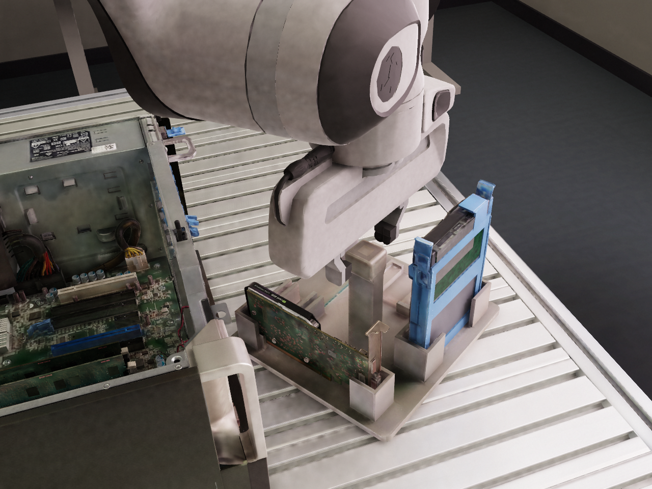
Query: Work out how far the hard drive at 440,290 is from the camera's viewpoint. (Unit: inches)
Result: About 25.2 in
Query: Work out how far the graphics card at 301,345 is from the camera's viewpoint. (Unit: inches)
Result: About 26.3 in
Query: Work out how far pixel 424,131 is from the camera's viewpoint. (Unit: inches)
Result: About 20.7 in
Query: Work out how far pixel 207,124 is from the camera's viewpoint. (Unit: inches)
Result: About 44.3 in
